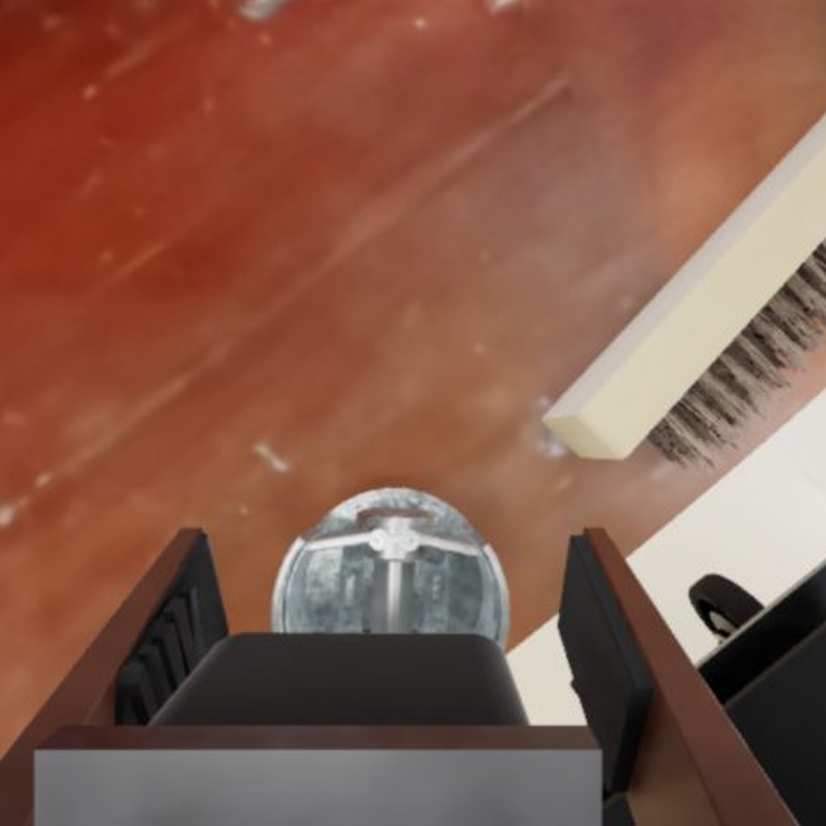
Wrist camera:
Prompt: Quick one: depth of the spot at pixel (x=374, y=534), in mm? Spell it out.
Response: one hundred nineteen millimetres

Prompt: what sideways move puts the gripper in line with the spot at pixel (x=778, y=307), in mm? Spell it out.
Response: right by ninety-four millimetres

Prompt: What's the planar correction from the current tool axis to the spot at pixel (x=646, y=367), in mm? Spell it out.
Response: right by fifty-eight millimetres / up by thirty-eight millimetres

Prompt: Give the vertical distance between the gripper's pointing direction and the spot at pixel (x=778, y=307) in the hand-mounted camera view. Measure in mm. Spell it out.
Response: up by forty-nine millimetres

